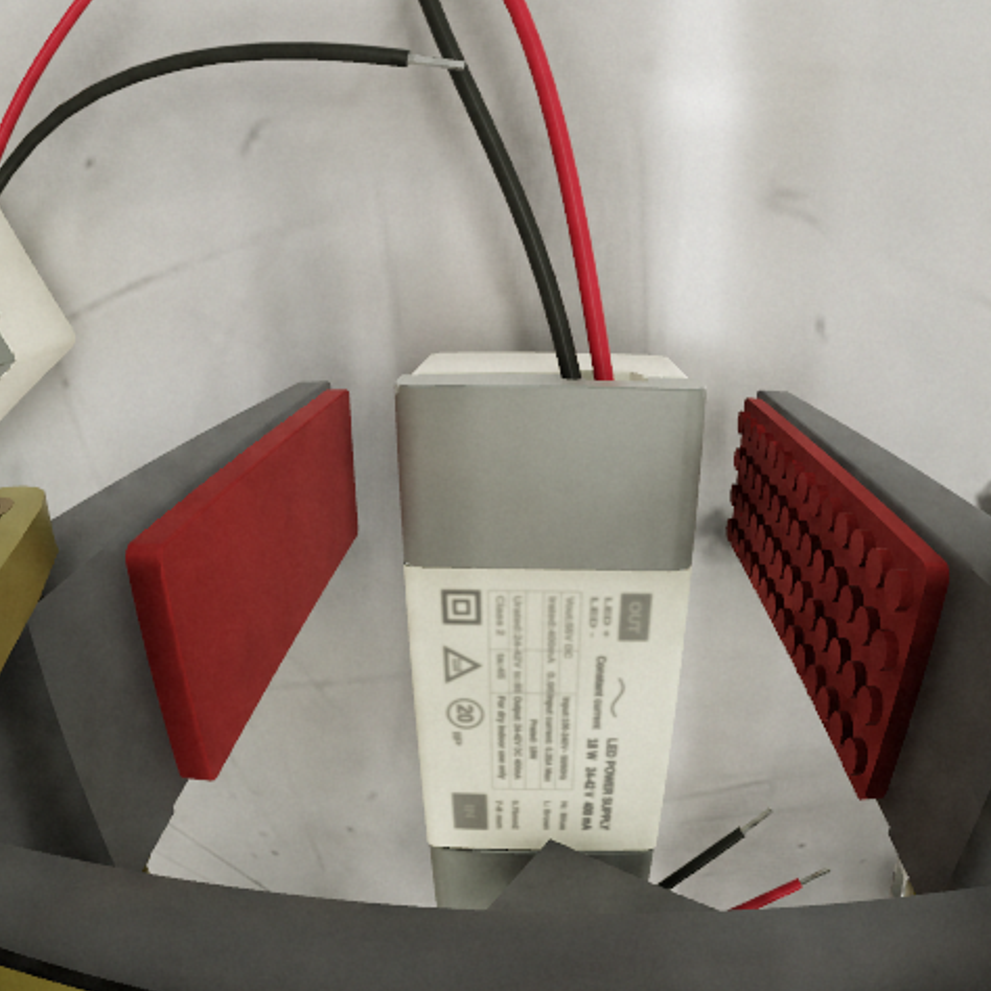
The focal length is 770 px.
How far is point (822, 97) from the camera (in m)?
0.10
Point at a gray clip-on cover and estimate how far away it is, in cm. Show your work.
Position in the image: (613, 465)
Edge pixels: (399, 472), (700, 472)
Size in the image = 700 - 399 = 301 px
Real size ≈ 3.8 cm
Depth = focal length * real size / size in the image = 770 * 3.8 / 301 = 9.7 cm
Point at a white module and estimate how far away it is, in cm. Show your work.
Position in the image: (523, 707)
Edge pixels: (413, 705), (675, 709)
Size in the image = sqrt((675 - 413)^2 + (709 - 705)^2) = 262 px
Real size ≈ 3.9 cm
Depth = focal length * real size / size in the image = 770 * 3.9 / 262 = 11.5 cm
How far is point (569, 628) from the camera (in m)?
0.11
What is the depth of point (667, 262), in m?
0.11
